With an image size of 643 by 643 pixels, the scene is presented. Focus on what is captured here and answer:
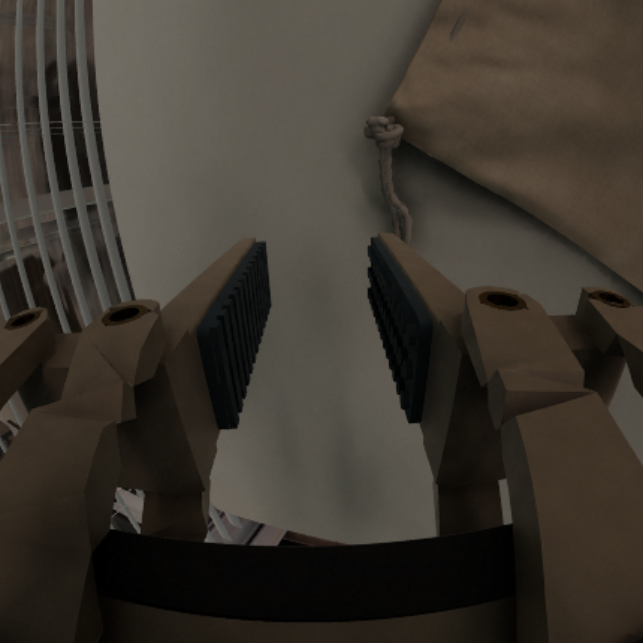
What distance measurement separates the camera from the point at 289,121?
18.8cm

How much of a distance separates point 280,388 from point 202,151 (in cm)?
16.7

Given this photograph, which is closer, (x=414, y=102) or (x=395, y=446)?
(x=414, y=102)

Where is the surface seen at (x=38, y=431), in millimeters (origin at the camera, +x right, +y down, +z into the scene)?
(-22, 8, 22)

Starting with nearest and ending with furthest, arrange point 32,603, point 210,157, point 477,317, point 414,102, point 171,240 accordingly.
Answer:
point 32,603, point 477,317, point 414,102, point 210,157, point 171,240

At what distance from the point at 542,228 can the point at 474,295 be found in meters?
0.149

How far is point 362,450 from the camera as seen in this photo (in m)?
0.247

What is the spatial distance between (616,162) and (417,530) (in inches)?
10.85

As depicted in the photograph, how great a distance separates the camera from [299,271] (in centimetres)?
21.9

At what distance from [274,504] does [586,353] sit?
12.84 inches

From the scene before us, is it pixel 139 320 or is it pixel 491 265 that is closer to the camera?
pixel 139 320

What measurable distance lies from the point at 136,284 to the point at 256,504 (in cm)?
22.6

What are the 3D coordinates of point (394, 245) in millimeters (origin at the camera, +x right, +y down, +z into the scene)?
(17, -18, 86)

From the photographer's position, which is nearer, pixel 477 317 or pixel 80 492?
pixel 80 492

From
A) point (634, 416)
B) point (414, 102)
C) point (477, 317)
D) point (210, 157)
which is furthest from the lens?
point (210, 157)

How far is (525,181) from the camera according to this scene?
143mm

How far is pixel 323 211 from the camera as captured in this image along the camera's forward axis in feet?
0.655

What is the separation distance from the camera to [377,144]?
14.6 centimetres

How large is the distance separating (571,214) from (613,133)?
0.152ft

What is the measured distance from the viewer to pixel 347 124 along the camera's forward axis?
0.177 metres

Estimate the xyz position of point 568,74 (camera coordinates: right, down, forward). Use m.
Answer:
(0.109, -0.110, 0.116)

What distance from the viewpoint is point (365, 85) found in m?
0.165

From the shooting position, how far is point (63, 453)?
0.020 meters
